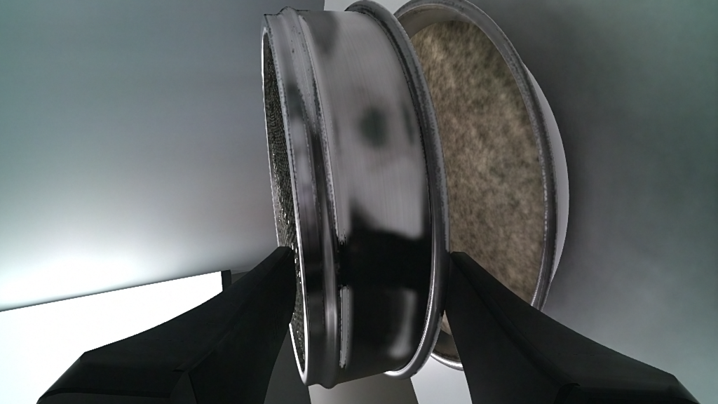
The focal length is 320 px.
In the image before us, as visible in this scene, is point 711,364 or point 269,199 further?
point 269,199

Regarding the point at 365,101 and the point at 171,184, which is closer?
the point at 365,101

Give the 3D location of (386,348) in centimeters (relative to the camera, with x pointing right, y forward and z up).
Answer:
(1.1, 12.4, -5.7)

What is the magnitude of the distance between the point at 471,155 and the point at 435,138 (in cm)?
6.6

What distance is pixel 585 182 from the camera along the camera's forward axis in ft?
0.443

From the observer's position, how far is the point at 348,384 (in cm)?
65.6

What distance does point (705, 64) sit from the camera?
0.096 m

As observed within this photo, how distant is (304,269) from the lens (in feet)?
0.329

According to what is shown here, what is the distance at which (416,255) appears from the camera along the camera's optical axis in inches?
4.27

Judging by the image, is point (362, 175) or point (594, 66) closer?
point (362, 175)

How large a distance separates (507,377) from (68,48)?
1107 mm

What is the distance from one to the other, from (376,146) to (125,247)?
1881 millimetres

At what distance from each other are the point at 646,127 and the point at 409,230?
0.299 ft

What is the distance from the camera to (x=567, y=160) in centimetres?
14.1

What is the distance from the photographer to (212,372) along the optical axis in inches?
2.38

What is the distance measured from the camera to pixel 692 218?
104 millimetres

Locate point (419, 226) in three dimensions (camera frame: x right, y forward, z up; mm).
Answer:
(20, 107, -8)
